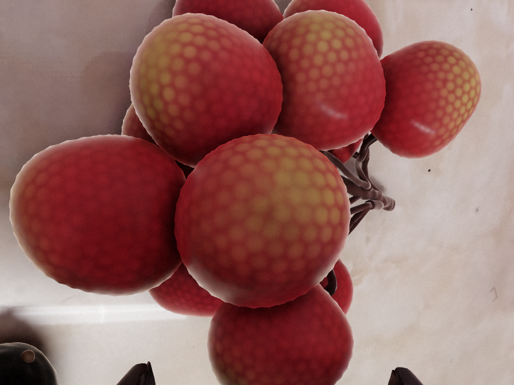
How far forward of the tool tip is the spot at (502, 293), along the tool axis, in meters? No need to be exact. about 0.19m
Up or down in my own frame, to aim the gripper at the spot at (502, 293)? down
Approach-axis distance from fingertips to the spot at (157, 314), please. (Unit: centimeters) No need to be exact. about 6cm
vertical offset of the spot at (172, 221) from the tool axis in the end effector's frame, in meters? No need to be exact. up by 0.04m
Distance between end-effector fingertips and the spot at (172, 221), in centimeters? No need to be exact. about 5cm
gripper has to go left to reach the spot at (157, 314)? yes
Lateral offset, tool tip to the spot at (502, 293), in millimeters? right by 190mm
